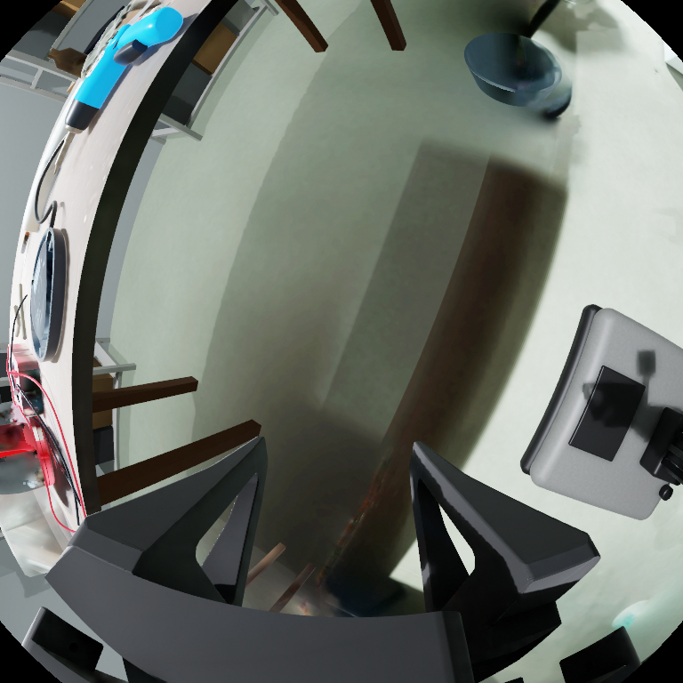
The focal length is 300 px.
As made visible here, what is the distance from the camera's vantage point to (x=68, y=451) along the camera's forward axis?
0.774 feet

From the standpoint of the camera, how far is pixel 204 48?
91.4 centimetres

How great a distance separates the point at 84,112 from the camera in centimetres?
18.7

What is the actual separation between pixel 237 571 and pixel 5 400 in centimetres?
169.4

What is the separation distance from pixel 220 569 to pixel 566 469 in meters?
0.78

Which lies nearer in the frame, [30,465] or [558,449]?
[30,465]

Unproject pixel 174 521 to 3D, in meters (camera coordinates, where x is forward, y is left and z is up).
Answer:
(0.046, 0.033, -0.035)

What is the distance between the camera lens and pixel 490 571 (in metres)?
0.04

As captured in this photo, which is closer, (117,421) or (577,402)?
(577,402)

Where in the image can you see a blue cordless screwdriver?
(85, 114)

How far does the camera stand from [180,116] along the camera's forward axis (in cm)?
106.3

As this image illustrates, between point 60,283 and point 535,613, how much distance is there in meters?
0.37

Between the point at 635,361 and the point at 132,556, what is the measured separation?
0.84m

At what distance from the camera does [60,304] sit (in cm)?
20.4

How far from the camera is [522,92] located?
0.58 metres

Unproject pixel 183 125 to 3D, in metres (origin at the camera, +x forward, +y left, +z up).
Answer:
(1.083, 0.772, 1.054)

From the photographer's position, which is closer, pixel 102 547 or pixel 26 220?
pixel 102 547

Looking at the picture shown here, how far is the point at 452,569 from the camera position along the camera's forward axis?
74mm

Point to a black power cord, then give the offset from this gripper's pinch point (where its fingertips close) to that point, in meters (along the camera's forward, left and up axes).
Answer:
(53, 214), offset (0.103, 0.329, 0.188)
